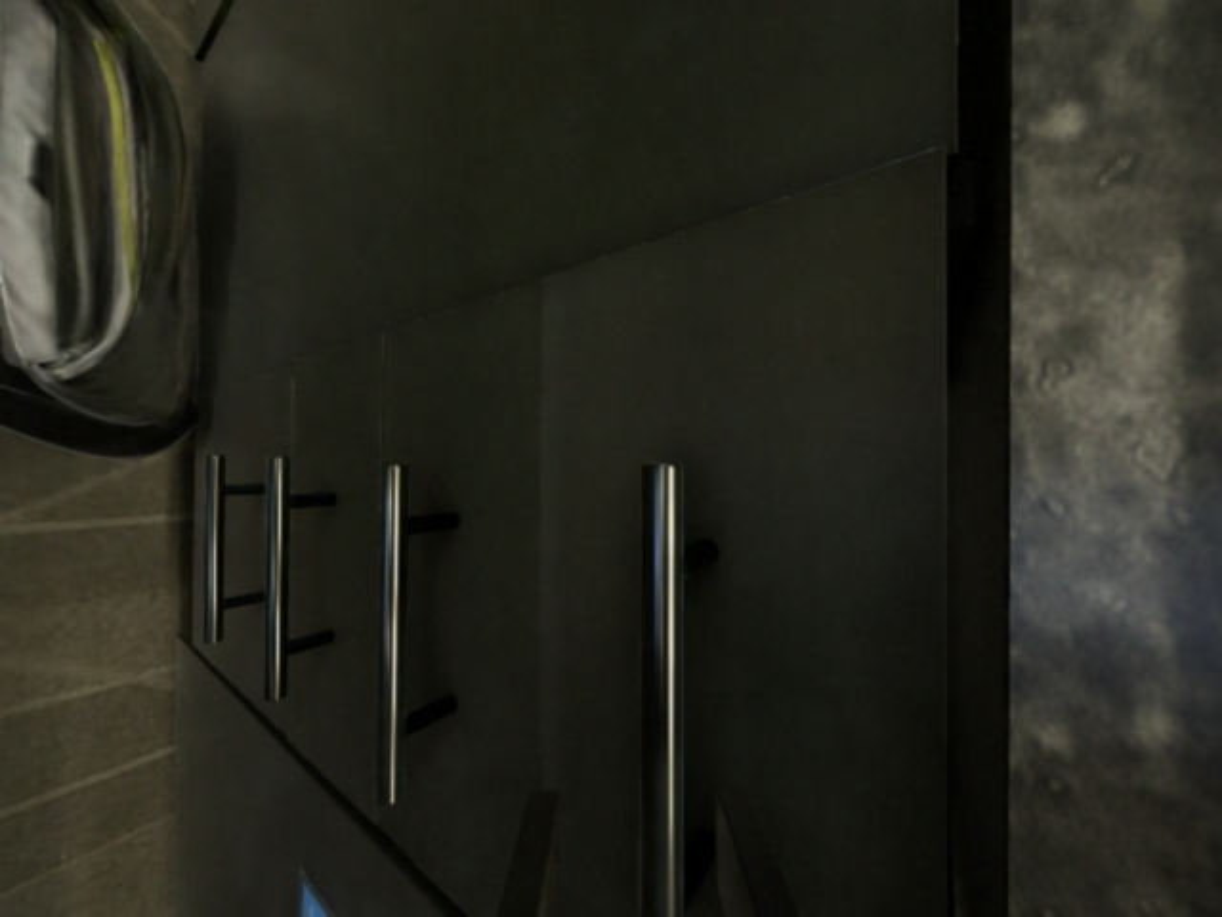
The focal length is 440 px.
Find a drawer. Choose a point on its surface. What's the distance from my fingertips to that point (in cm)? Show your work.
Where the fingertips would meet: pixel (637, 831), depth: about 9.9 cm
Drawer: pixel (487, 698), depth: about 21.1 cm
Forward = object depth - fingertip depth = 21.1 - 9.9 = 11.2 cm
Right of the fingertips: about -6.5 cm
Down from the fingertips: about 3.1 cm
Distance = sqrt(forward^2 + right^2 + down^2) = sqrt(11.2^2 + (-6.5)^2 + 3.1^2) = 13.3 cm
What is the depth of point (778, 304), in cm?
13.3
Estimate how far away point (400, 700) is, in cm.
19.9
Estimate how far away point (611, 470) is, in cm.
16.9
